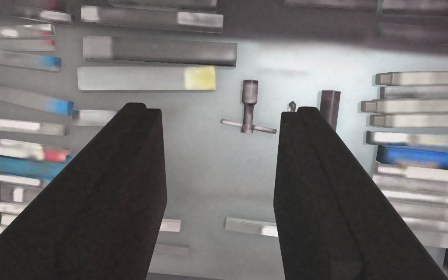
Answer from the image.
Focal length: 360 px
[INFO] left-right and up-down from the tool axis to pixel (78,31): 17.7 centimeters left / 3.4 centimeters down
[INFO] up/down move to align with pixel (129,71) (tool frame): 7.1 centimeters down
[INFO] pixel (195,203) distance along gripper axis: 30.1 centimeters
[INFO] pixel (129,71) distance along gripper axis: 32.8 centimeters
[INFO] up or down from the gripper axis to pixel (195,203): down
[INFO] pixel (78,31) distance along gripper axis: 36.5 centimeters
